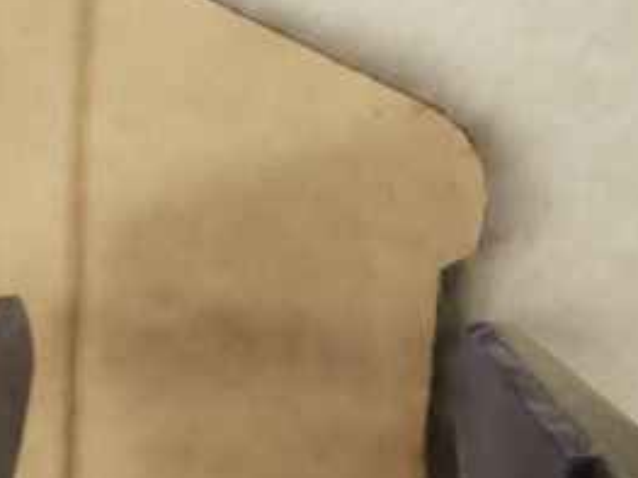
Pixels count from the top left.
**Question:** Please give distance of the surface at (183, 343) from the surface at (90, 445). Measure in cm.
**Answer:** 2.0 cm

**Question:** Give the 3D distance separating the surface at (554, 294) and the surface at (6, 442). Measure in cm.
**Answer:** 6.3 cm

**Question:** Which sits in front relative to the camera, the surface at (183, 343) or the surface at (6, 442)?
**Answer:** The surface at (6, 442)

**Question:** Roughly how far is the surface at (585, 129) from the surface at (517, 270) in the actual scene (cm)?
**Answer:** 1.8 cm

